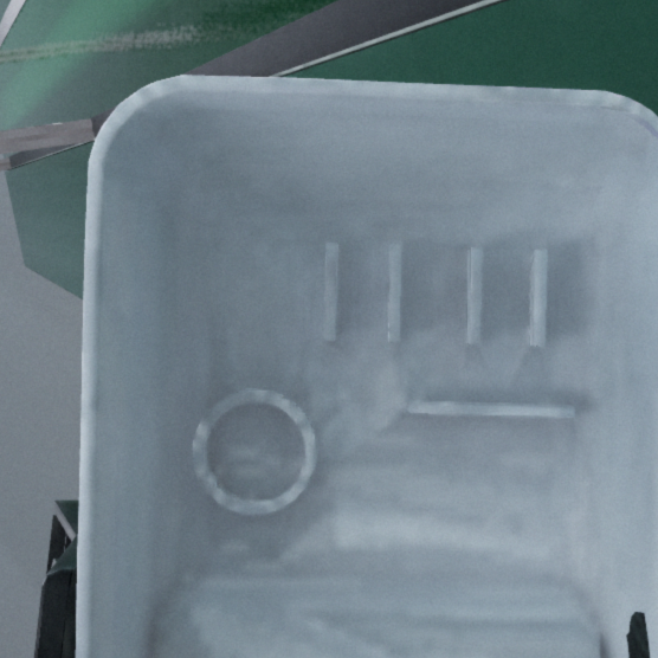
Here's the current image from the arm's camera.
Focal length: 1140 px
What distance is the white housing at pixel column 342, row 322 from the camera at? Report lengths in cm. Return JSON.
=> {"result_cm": 14.4}
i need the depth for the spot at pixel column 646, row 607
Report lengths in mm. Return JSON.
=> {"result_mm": 128}
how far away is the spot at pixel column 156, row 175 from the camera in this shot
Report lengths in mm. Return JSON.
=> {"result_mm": 136}
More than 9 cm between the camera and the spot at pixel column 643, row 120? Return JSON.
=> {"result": true}
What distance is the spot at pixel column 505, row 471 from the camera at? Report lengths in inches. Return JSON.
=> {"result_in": 5.6}
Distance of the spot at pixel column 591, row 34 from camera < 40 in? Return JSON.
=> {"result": true}
